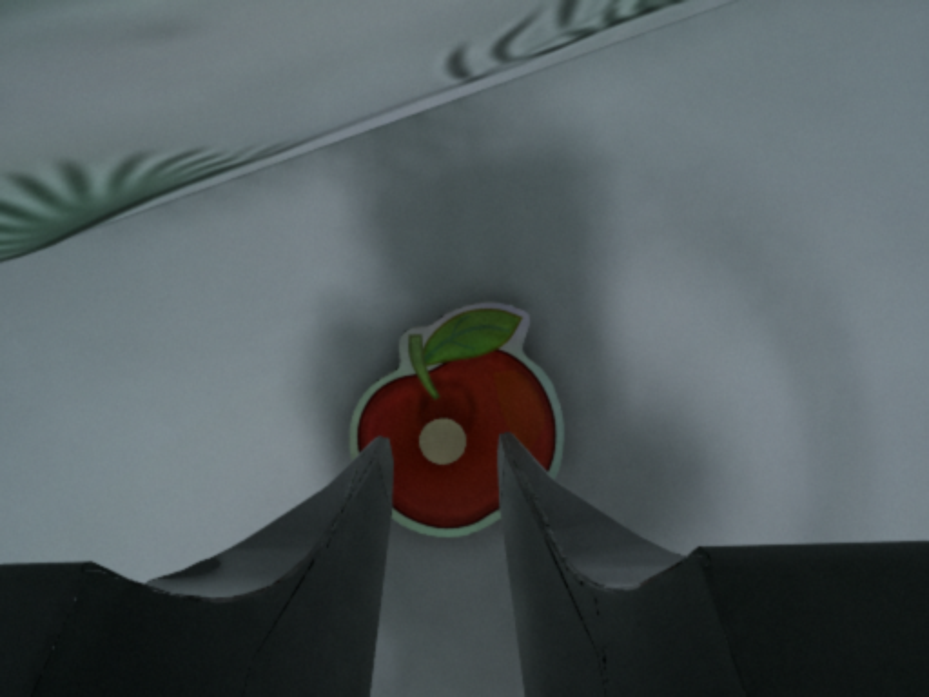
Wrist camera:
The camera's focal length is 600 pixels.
For the fingers to line up with the spot at (x=701, y=19), the hand should shift 7 centimetres right.
With respect to the gripper tips, the lateral displacement of the spot at (x=176, y=204) is 7 centimetres left.
Measured at the fingertips, my distance to the spot at (x=138, y=229) is 10 centimetres.
Along the camera's viewing axis, the spot at (x=701, y=19) is 16 centimetres out.
The along-axis distance from the fingertips to the spot at (x=176, y=204) works out to 6 centimetres.
